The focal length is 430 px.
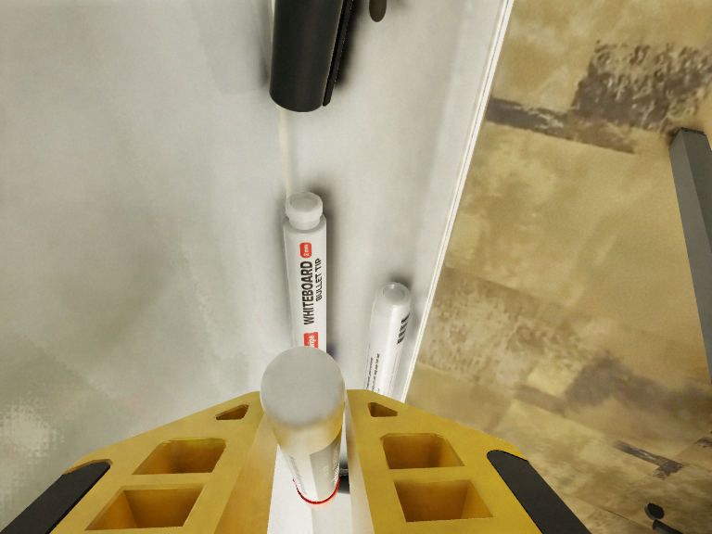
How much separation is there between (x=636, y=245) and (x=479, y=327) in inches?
20.25

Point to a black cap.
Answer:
(307, 59)

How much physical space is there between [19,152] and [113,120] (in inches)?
0.72

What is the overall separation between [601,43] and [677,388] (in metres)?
0.97

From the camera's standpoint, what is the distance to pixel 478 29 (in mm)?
97

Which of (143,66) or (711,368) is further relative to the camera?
(711,368)

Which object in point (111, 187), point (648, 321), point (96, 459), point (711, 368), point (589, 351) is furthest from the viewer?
point (589, 351)

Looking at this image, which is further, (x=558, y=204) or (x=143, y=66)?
(x=558, y=204)

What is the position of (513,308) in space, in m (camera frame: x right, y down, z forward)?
(0.460, 0.121, 1.247)

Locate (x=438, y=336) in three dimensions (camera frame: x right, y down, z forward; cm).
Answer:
(28.3, 24.1, 146.7)

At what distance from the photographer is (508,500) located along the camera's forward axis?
55 millimetres

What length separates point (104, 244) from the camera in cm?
8.9

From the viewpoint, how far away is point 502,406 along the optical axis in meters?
1.57

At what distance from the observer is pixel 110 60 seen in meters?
0.08

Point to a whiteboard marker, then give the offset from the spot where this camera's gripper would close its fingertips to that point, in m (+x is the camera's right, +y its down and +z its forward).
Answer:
(383,365), offset (0.022, 0.012, 0.091)

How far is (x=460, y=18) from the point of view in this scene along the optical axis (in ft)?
0.34

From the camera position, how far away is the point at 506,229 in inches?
42.79

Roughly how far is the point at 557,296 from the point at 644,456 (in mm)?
751

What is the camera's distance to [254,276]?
0.15 m
